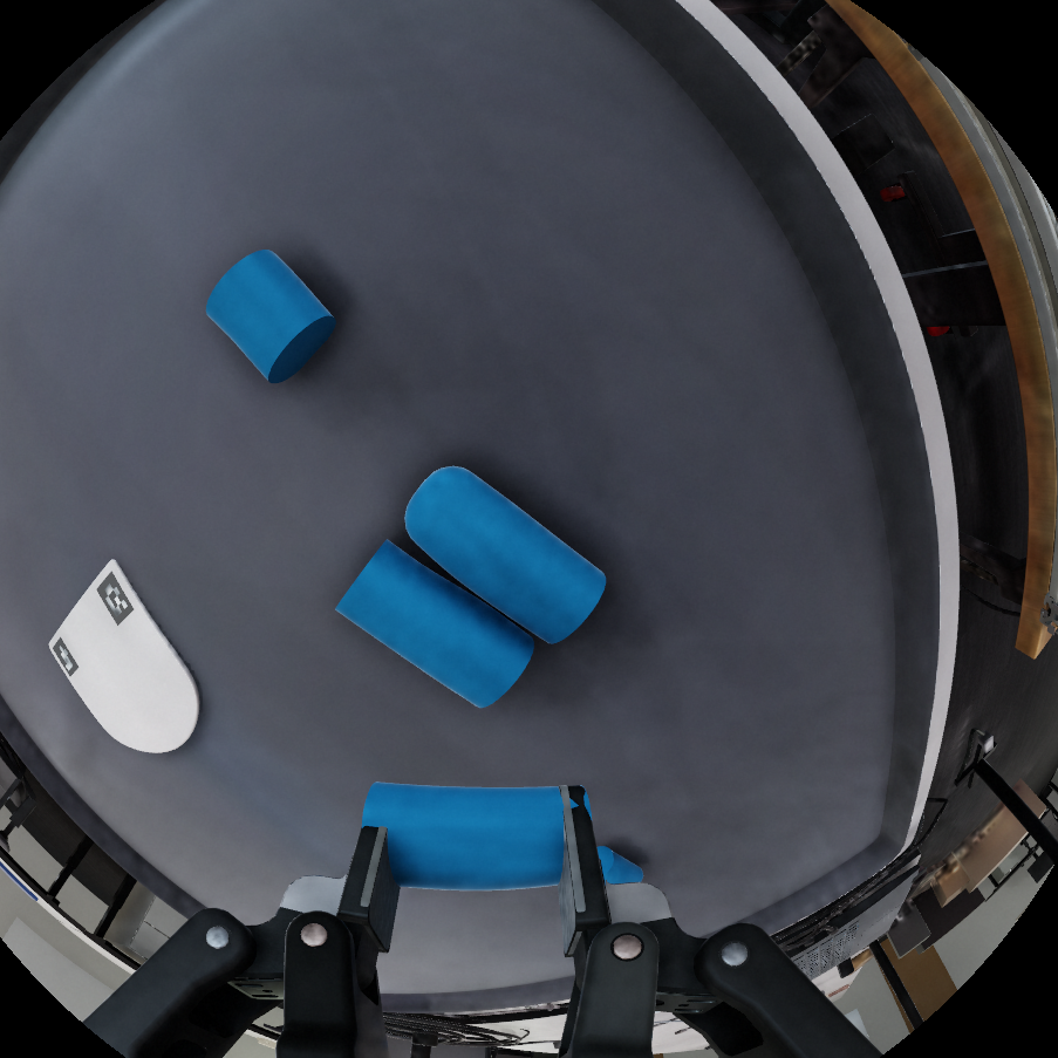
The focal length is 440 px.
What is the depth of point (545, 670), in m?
0.157
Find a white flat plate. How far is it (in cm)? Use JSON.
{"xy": [107, 649], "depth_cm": 15.7}
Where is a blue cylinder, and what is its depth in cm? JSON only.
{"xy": [459, 539], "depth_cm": 11.9}
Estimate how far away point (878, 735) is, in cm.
17.9
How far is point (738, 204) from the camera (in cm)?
10.5
